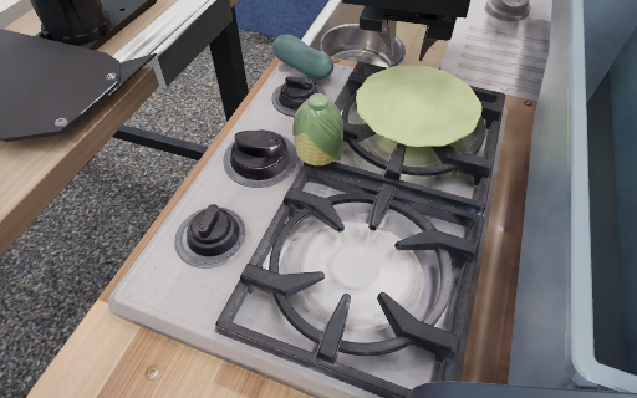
<question>Which object, the green cucumber located at (296,54) or the knob located at (256,147), has more distance to the camera?</question>
<answer>the green cucumber</answer>
<question>Judging from the image, how far is the corncob located at (326,118) from the knob located at (256,147)?</question>
<answer>2.4 inches</answer>
<question>is the camera less than 8 inches away from the corncob located at (326,118)
Return a boolean.</question>
<answer>false</answer>
